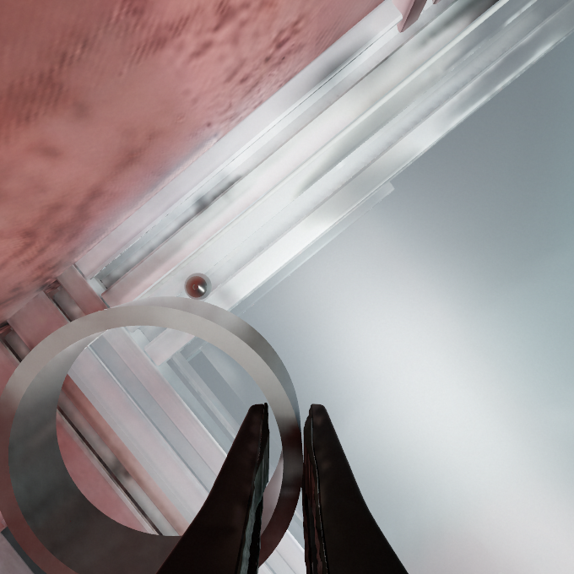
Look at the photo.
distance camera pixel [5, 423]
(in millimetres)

88 mm

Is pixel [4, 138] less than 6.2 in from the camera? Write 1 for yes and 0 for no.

1

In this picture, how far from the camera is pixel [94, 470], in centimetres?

15.3 cm

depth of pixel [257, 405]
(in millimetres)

93 mm

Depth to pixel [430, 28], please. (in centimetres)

13.9 cm

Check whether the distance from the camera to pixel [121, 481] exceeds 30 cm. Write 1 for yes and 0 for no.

0

